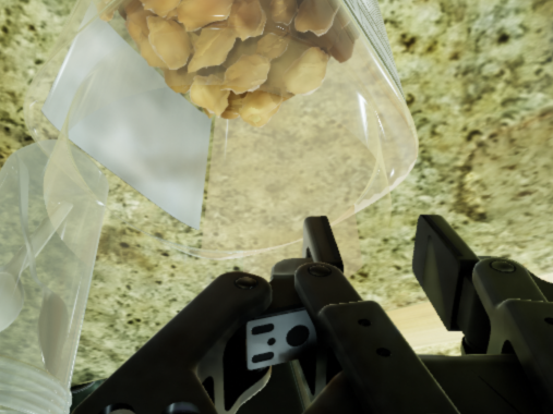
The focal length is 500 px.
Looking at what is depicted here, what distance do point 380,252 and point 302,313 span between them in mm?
353

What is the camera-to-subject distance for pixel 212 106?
10.17 inches

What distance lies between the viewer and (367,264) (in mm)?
474

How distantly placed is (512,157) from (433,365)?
31.8 cm

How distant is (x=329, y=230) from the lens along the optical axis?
15.2 centimetres

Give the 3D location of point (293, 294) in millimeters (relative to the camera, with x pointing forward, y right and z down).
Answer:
(123, 4, 22)

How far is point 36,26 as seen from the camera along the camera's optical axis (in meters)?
0.286

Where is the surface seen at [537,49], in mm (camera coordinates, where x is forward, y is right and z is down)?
(306, 152, -92)

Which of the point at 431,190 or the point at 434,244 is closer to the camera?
the point at 434,244

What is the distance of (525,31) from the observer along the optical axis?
297 millimetres

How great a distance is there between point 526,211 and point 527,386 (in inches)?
14.43

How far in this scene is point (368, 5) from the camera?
0.201m

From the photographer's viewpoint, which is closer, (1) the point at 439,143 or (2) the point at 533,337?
(2) the point at 533,337

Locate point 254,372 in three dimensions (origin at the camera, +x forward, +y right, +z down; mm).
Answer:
(121, -5, 40)

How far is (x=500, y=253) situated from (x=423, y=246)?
33.9 centimetres

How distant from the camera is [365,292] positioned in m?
0.513

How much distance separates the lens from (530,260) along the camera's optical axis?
472 millimetres

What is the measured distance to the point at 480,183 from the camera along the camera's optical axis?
392 millimetres

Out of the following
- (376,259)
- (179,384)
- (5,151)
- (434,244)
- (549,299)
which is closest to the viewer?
(179,384)

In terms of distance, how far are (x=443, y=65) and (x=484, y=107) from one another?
4.7 cm

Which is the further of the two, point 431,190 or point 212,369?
point 431,190

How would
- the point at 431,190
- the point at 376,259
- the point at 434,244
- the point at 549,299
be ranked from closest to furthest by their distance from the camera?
1. the point at 549,299
2. the point at 434,244
3. the point at 431,190
4. the point at 376,259
